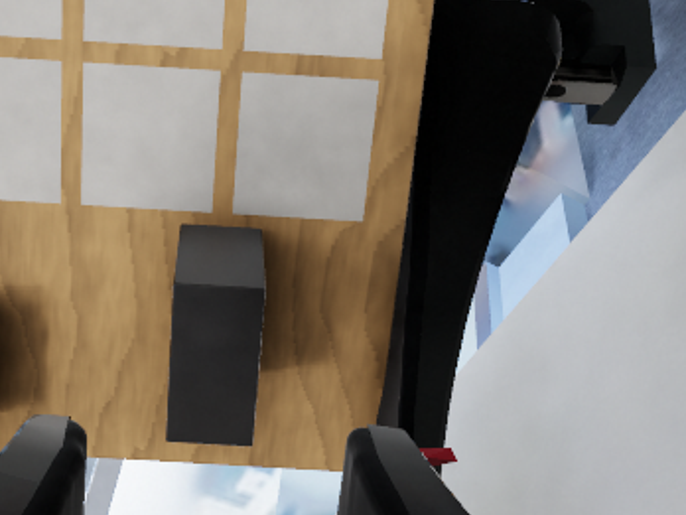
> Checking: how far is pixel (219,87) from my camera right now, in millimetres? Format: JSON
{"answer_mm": 163}
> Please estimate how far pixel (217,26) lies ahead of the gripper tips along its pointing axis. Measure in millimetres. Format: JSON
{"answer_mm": 57}
